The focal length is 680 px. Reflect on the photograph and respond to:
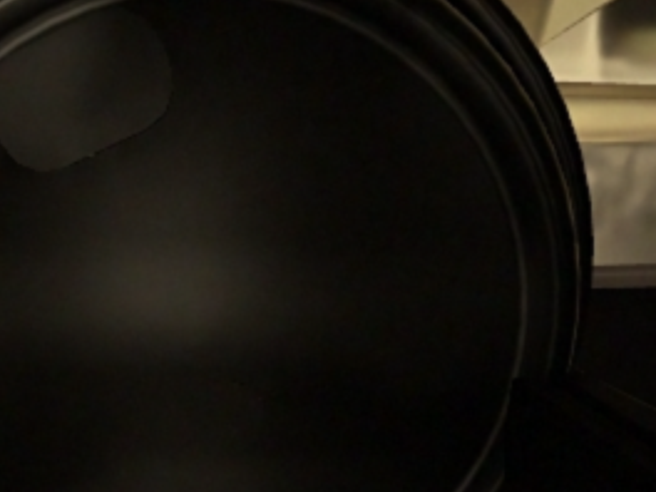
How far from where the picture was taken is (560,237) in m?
0.07

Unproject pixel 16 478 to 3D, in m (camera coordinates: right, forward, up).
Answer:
(-0.032, 0.062, -0.024)

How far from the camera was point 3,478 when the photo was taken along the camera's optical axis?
0.204 ft

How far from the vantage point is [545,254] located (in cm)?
7.0

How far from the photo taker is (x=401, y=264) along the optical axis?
0.07 metres

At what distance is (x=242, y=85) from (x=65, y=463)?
40 millimetres

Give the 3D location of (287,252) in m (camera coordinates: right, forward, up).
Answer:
(-0.005, 0.065, -0.001)

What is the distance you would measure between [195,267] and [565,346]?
0.04 meters

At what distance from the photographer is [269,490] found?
0.07 meters

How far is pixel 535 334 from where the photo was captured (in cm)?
7.1

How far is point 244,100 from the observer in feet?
0.21

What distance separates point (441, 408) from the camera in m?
0.07

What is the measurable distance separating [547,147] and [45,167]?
4.4cm
